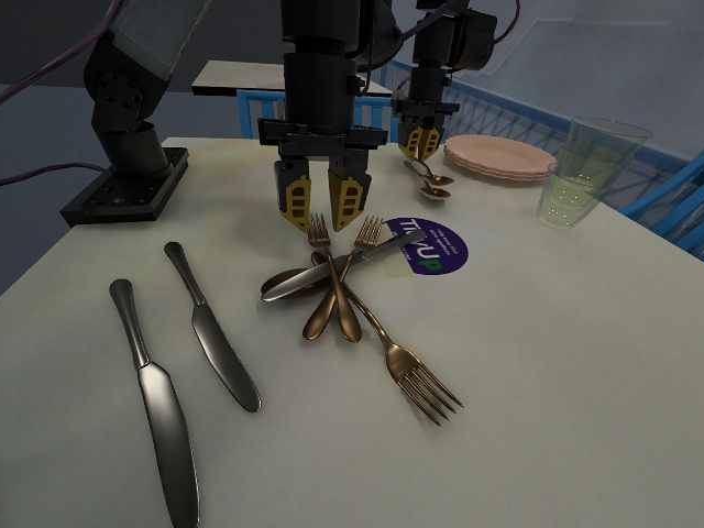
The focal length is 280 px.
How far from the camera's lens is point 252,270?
301 mm

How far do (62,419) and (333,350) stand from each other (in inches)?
6.96

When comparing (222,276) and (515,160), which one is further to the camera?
(515,160)

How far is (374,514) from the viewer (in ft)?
0.506

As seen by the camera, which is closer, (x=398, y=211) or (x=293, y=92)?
(x=293, y=92)

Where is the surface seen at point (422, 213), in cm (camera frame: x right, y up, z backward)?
(10.9, 7.5, -41.3)

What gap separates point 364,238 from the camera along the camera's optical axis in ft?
1.146

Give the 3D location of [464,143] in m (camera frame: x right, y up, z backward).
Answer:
(0.260, 0.275, -0.624)

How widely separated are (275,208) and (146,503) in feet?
1.054

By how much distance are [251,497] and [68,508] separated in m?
0.092

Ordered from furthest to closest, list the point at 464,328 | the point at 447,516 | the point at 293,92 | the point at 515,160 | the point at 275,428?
the point at 515,160 > the point at 464,328 > the point at 293,92 > the point at 275,428 > the point at 447,516

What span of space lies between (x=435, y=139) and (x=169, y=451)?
519 millimetres

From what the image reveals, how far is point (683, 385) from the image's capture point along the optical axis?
219 millimetres

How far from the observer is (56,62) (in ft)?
0.902

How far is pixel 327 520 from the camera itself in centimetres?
15.2

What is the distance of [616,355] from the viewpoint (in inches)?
9.38

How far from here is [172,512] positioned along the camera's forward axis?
0.498 feet
